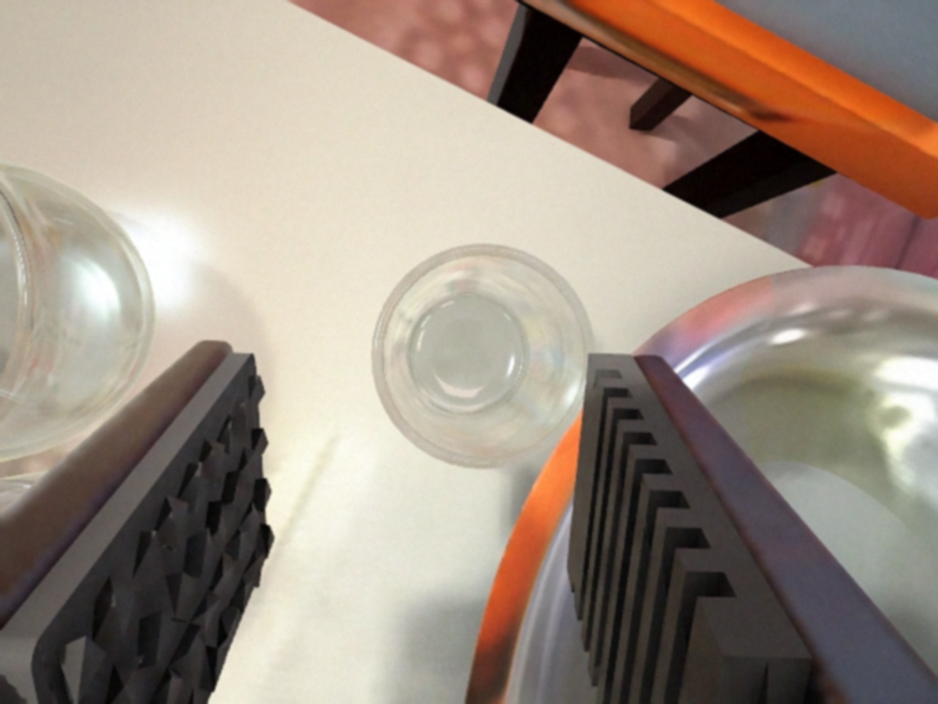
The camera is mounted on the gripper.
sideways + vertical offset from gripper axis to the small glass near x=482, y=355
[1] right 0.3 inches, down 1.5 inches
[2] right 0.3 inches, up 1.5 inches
1
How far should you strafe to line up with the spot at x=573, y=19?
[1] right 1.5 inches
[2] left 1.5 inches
1
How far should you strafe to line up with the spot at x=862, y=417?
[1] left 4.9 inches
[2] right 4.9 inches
2
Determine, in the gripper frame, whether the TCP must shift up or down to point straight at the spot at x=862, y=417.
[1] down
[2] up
1
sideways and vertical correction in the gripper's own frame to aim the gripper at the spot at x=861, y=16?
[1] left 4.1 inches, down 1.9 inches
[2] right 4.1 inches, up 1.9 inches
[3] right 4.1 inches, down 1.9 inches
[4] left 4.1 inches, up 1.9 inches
2
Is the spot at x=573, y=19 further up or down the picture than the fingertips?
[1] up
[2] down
1
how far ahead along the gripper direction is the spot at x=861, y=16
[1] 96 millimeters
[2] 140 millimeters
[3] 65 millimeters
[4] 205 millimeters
2
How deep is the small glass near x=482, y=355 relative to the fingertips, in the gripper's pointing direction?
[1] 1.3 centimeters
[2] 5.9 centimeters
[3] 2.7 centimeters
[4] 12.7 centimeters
4
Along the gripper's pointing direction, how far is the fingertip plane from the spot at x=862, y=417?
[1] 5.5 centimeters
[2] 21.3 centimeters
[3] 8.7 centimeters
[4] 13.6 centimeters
4
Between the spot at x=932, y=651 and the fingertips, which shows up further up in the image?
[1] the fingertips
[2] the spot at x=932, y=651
1
